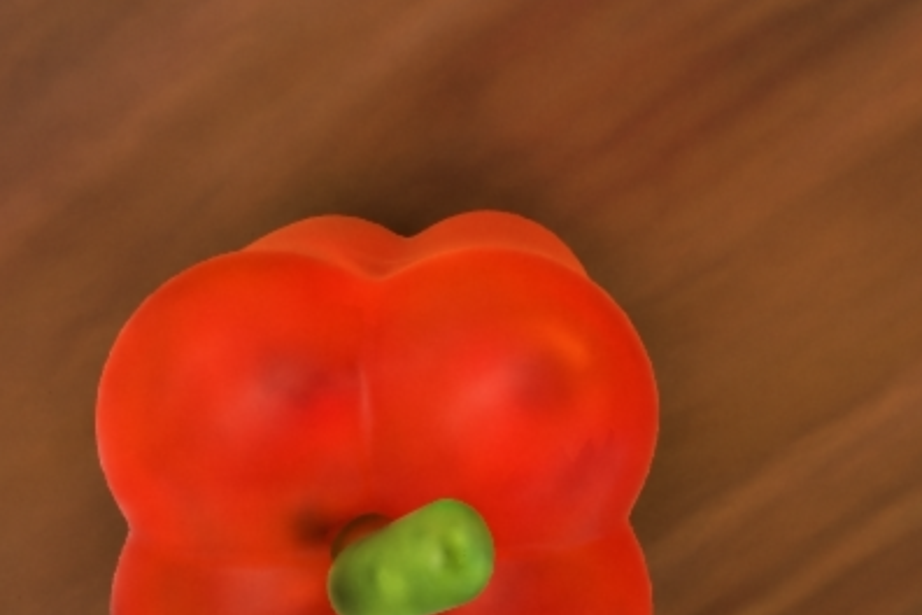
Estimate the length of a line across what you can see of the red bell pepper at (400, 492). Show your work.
Real span ≈ 4.1 cm
Endpoints: (112, 492), (639, 492)
Span in the image = 639 - 112 = 527 px
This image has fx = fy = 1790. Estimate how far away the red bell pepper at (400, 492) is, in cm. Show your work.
Distance = focal length × real span / span in the image = 1790 × 4.1 / 527 = 13.9 cm
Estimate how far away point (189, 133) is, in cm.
18.6
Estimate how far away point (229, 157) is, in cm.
18.6
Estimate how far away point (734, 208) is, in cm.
18.8
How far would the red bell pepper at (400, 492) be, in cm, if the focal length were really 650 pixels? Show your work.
Distance = focal length × real span / span in the image = 650 × 4.1 / 527 = 5.1 cm
